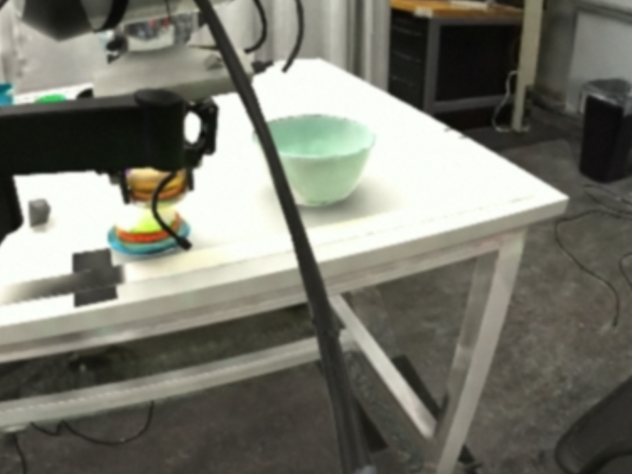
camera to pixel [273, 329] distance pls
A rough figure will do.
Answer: 1.7 metres.
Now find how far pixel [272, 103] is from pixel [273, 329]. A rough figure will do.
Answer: 0.8 metres.
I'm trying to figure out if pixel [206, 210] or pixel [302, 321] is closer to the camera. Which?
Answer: Pixel [206, 210].
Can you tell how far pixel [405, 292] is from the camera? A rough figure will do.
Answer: 1.8 metres.
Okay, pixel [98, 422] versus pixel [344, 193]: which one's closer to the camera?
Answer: Pixel [344, 193].
